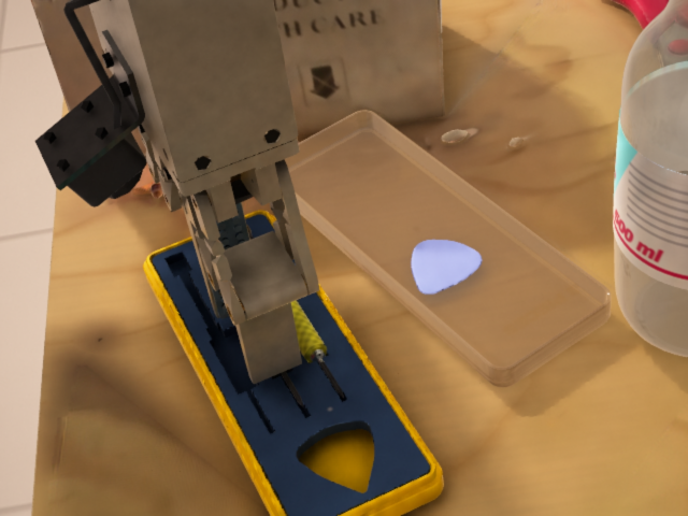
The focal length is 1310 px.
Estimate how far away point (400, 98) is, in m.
0.617
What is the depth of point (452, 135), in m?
0.609
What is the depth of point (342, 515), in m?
0.454
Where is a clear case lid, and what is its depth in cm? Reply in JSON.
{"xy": [402, 199], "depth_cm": 58.4}
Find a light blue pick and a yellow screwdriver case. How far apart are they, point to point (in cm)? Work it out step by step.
Light blue pick: at (431, 266), depth ≈ 54.9 cm
Yellow screwdriver case: at (212, 392), depth ≈ 50.6 cm
Gap across the image ≈ 10.0 cm
Depth gap = 54.9 − 50.6 = 4.3 cm
Distance = √(gap across the image² + depth gap²) = √(10.0² + 4.3²) = 10.9 cm
